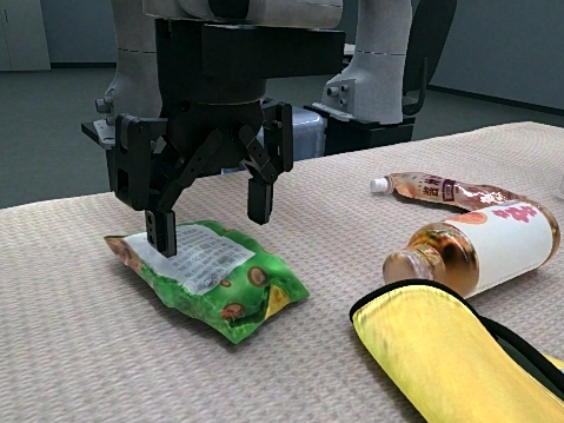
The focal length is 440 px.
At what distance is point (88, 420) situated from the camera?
0.812ft

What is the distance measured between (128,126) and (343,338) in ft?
0.670

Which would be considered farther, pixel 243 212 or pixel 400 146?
pixel 400 146

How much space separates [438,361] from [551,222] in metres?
0.219

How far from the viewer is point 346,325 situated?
333 millimetres

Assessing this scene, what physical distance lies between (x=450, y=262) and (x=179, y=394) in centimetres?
21.2

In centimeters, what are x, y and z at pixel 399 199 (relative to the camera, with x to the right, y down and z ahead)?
(15.4, -1.5, 57.2)

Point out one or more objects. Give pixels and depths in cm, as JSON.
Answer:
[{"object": "brown pouch", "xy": [410, 183], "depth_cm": 58.3}, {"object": "green snack packet", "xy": [208, 286], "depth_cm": 32.1}]

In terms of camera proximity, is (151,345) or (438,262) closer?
(151,345)

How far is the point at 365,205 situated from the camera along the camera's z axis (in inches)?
21.56

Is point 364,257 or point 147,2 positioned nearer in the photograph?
point 147,2

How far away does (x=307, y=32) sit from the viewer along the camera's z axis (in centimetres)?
25.8

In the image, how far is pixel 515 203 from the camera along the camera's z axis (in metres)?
0.400

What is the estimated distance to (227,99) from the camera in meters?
0.289

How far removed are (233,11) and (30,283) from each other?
0.893ft

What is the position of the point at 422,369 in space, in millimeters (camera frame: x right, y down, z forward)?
(81, 91, 251)

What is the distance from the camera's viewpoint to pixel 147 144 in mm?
286

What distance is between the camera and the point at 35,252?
40.8 cm
